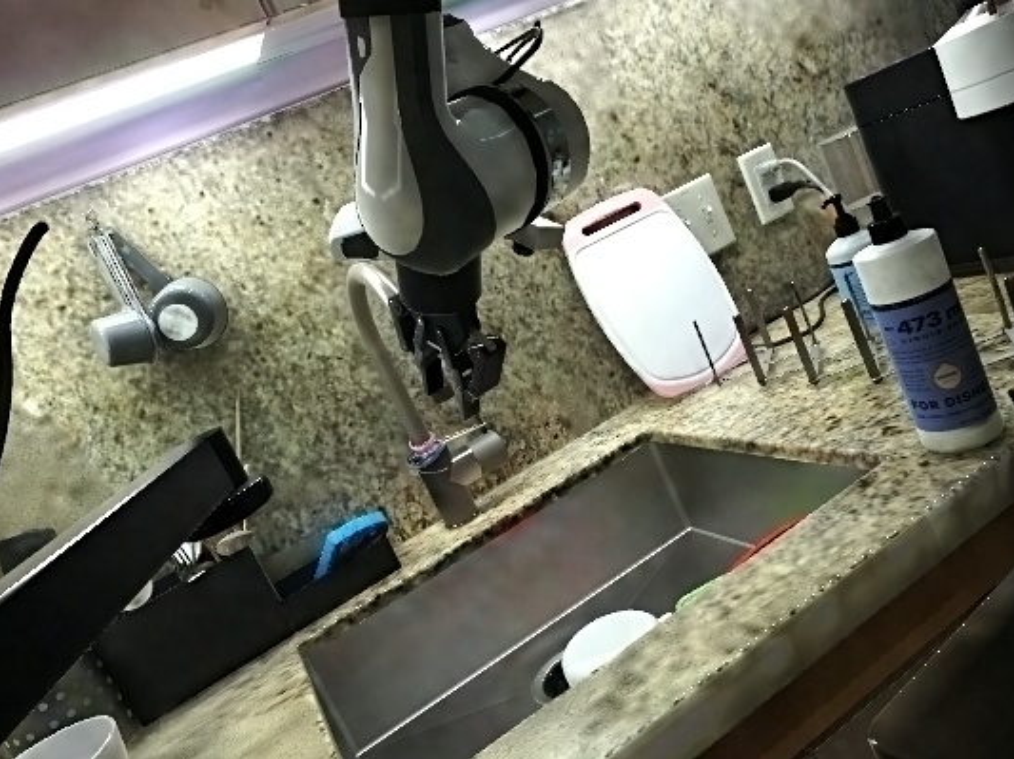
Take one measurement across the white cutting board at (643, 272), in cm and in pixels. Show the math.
Physical size ~ 29.9 cm
Edges: (601, 202), (708, 380)
Size in pixels = sqrt((708 - 601)**2 + (380 - 202)**2) = 208 px
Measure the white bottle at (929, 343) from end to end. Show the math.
Physical size ~ 17.7 cm
Edges: (892, 241), (968, 448)
Size in pixels = sqrt((968 - 892)**2 + (448 - 241)**2) = 221 px
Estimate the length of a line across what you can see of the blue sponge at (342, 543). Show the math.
Physical size ~ 9.2 cm
Edges: (319, 559), (386, 517)
Size in pixels = sqrt((386 - 319)**2 + (559 - 517)**2) = 79 px
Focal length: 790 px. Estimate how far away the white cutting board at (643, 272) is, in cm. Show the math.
Distance = focal length * physical size / size in pixels = 790 * 29.9 / 208 = 113.6 cm
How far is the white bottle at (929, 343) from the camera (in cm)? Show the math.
Distance = focal length * physical size / size in pixels = 790 * 17.7 / 221 = 63.3 cm
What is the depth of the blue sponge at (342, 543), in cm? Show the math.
Distance = focal length * physical size / size in pixels = 790 * 9.2 / 79 = 92.0 cm
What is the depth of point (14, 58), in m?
0.641
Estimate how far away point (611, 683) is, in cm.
55.2
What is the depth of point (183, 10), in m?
0.686
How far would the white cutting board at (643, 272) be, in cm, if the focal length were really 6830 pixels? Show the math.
Distance = focal length * physical size / size in pixels = 6830 * 29.9 / 208 = 981.8 cm
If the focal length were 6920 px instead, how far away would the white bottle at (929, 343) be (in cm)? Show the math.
Distance = focal length * physical size / size in pixels = 6920 * 17.7 / 221 = 554.2 cm
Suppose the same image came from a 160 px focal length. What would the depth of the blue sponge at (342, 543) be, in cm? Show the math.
Distance = focal length * physical size / size in pixels = 160 * 9.2 / 79 = 18.6 cm
